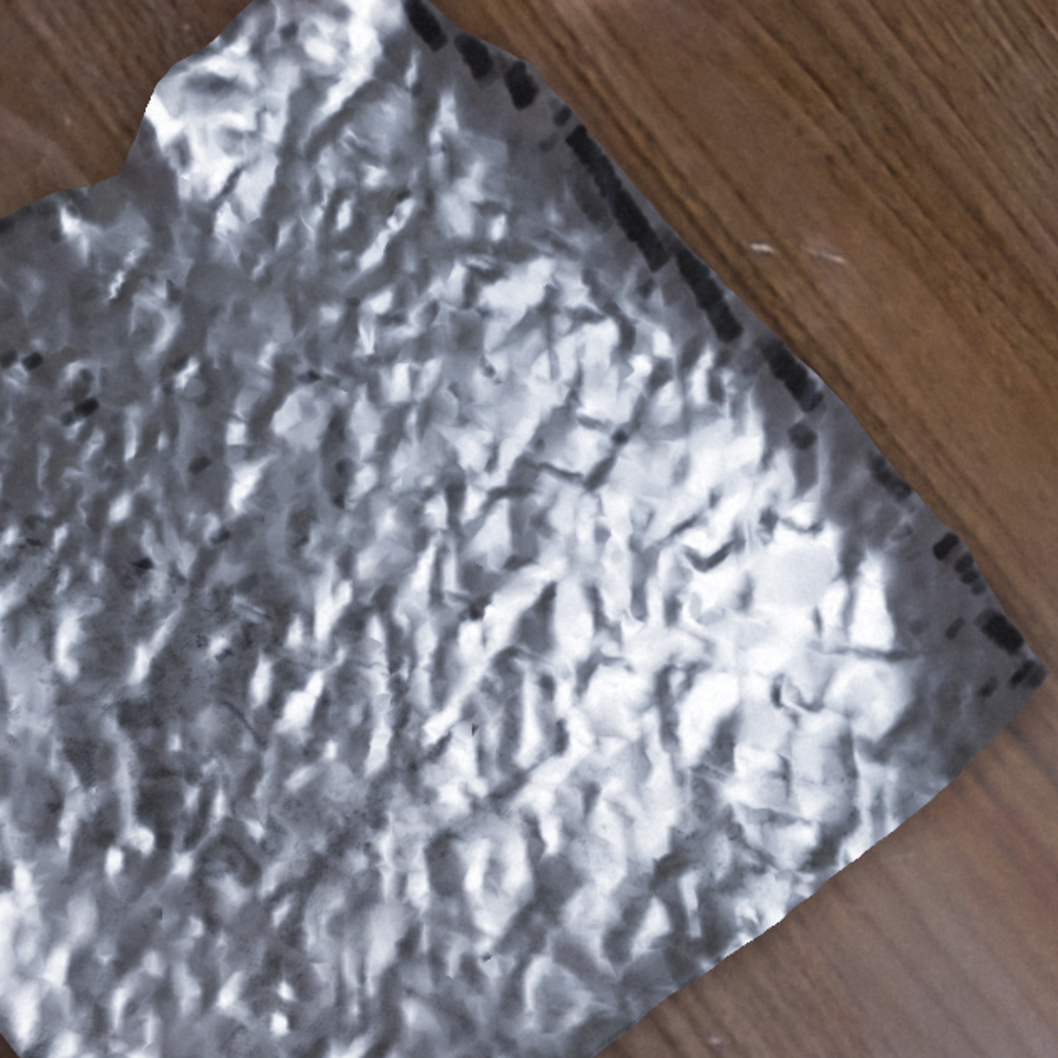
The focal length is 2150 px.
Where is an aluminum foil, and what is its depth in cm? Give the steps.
Location: (526, 626)
Opposite edges: (54, 192), (645, 1014)
Apparent span = sqrt((645 - 54)**2 + (1014 - 192)**2) = 1012 px
True span ~ 25.3 cm
Distance = focal length * true span / apparent span = 2150 * 25.3 / 1012 = 53.8 cm
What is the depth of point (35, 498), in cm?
52.9
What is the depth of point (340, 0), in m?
0.549
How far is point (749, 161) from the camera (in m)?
0.543
